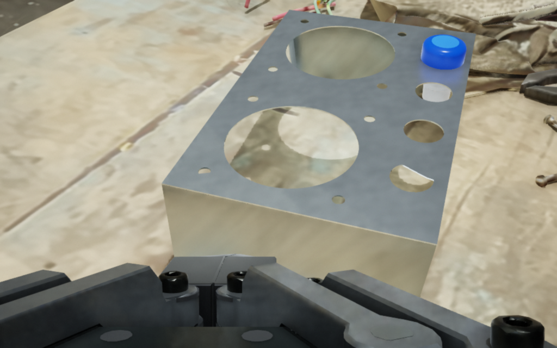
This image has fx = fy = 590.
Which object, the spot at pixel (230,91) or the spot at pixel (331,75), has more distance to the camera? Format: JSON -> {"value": "spot at pixel (331,75)"}
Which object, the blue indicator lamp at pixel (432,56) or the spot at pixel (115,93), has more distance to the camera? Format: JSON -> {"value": "spot at pixel (115,93)"}
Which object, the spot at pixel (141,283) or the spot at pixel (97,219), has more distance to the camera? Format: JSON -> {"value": "spot at pixel (97,219)"}
